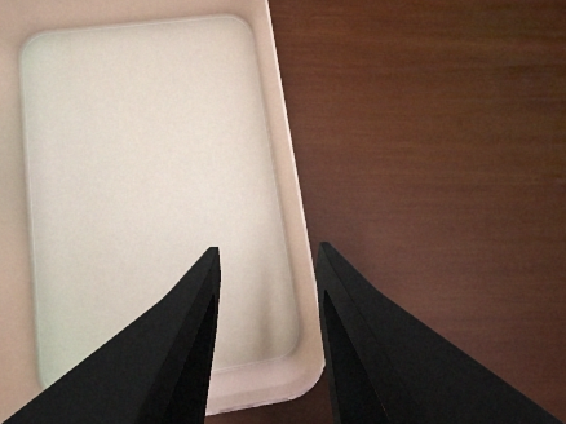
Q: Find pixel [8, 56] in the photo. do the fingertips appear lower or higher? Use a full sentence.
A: In the photo, the fingertips appear lower than pixel [8, 56].
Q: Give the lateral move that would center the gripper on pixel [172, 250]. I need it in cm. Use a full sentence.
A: The lateral move that lines the hand up with pixel [172, 250] is 6.2 cm left.
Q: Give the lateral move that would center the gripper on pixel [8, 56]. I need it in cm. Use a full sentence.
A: The lateral move that lines the hand up with pixel [8, 56] is 17.1 cm left.
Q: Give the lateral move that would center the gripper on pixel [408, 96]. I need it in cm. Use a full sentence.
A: The lateral move that lines the hand up with pixel [408, 96] is 10.7 cm right.
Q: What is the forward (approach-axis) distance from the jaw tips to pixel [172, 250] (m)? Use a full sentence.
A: The fingertips would draw even with pixel [172, 250] after a forward move of 0.087 m.
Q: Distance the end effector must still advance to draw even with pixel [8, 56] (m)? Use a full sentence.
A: Along the gripper's pointing direction, pixel [8, 56] lies ahead of the fingertips by 0.158 m.
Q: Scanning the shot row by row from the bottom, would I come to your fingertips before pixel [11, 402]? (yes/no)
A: No.
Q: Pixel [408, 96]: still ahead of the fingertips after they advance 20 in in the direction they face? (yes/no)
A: No
